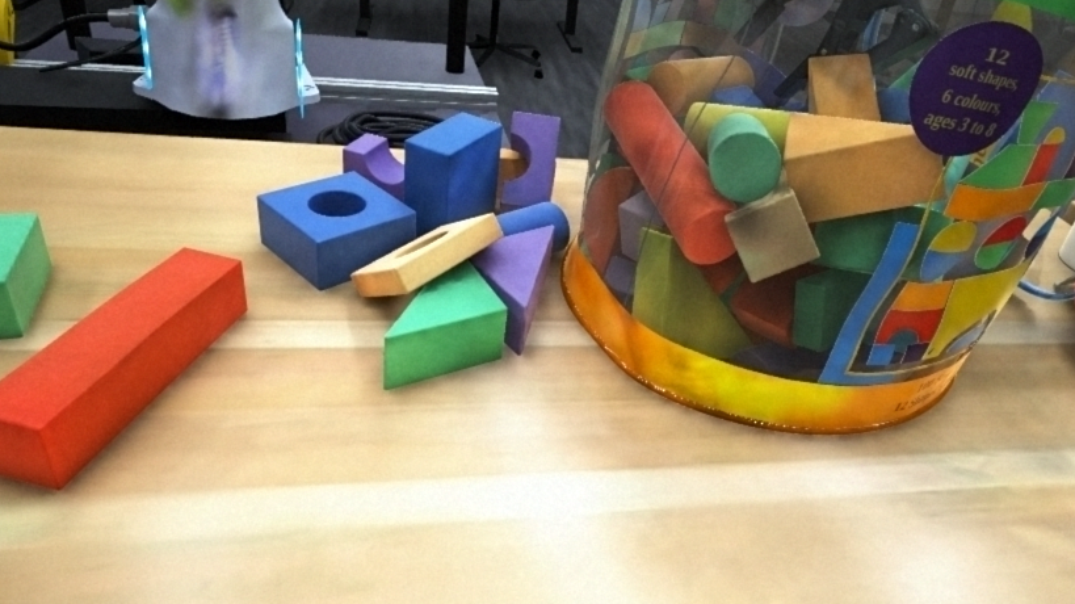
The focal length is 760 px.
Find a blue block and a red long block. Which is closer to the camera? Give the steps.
Blue block: at (328, 219), depth ≈ 49.4 cm
Red long block: at (167, 330), depth ≈ 38.8 cm
Comparison: 38.8 < 49.4
Closer: red long block
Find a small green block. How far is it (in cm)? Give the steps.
Location: (463, 324)
Edge pixels: (384, 336), (503, 303)
Size in pixels = √((503 − 384)² + (336 − 303)²) = 123 px
True size ≈ 7.3 cm
Distance from the camera = focal length × true size ÷ size in pixels = 760 × 7.3 ÷ 123 = 45.1 cm
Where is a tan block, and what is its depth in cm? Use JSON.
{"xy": [437, 258], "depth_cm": 44.4}
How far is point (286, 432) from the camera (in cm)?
38.5
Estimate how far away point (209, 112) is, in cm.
78.5
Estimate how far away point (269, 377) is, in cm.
41.6
